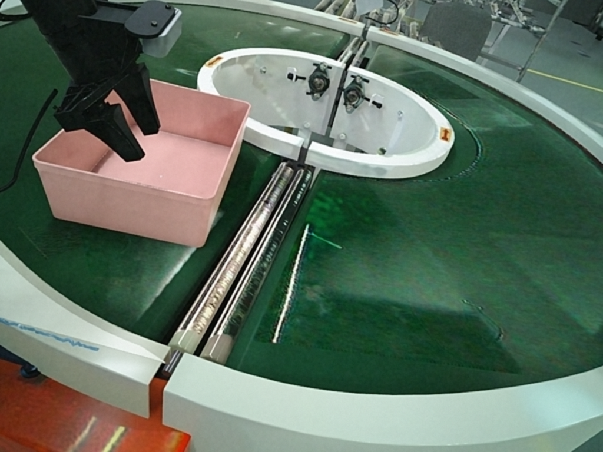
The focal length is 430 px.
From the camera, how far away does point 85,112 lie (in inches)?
16.14

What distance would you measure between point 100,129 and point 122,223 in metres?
0.179

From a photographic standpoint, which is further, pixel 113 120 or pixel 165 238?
pixel 165 238

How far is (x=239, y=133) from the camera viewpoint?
69.5 cm

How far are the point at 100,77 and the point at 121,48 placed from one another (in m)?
0.040

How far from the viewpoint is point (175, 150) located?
78.8 centimetres

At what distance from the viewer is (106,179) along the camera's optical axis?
0.542 m

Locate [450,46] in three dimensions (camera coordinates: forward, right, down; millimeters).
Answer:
(1811, 626, -757)

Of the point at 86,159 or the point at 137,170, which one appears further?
the point at 137,170

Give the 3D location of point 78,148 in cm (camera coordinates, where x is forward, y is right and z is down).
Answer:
(64.3, -33.3, -11.7)

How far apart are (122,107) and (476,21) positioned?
60.31 inches

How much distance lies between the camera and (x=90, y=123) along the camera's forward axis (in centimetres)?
43.6

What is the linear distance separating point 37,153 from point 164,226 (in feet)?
0.587

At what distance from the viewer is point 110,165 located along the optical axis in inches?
28.15

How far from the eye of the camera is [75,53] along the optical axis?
15.76 inches

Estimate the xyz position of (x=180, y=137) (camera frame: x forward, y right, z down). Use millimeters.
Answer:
(827, -233, -170)

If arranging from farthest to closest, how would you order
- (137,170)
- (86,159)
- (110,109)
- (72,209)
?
(137,170) > (86,159) > (72,209) > (110,109)

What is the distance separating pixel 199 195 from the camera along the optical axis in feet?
2.315

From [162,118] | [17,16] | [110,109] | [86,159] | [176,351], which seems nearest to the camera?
[17,16]

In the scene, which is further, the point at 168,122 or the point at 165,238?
the point at 168,122

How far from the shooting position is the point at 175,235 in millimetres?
602

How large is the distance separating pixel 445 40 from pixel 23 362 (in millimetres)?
1876

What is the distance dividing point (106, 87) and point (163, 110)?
1.325ft
